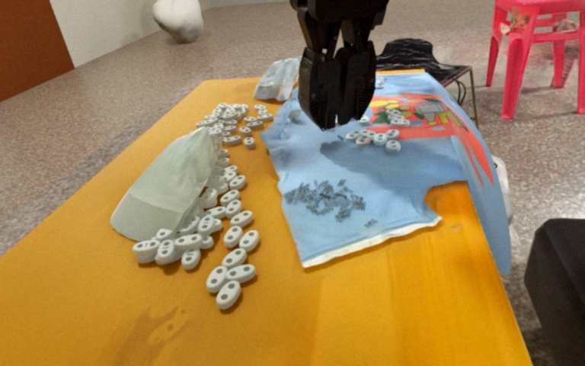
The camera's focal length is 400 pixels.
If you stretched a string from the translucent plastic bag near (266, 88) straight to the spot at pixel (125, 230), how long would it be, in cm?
About 33.0 centimeters.
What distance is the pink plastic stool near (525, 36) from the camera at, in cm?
Roughly 156.9 centimeters from the viewpoint.
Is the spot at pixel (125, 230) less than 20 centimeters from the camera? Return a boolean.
false
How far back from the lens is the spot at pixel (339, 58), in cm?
Its depth is about 42.8 centimeters.
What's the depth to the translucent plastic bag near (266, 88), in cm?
Somewhere near 60.5 centimeters.
